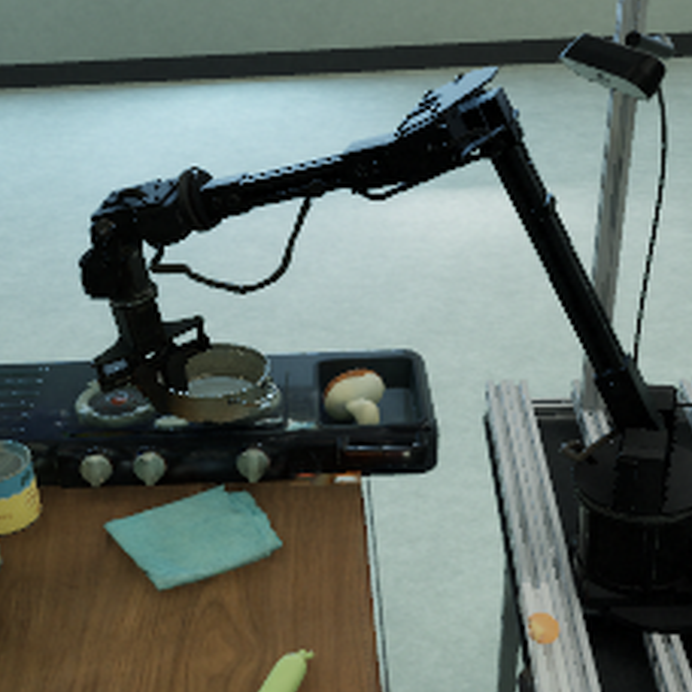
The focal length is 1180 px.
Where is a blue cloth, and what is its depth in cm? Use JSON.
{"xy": [238, 541], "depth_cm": 96.7}
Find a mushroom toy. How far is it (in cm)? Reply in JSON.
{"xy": [350, 396], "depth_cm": 109.1}
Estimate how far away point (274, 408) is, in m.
1.069
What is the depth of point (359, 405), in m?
1.073
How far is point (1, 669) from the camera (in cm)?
86.1
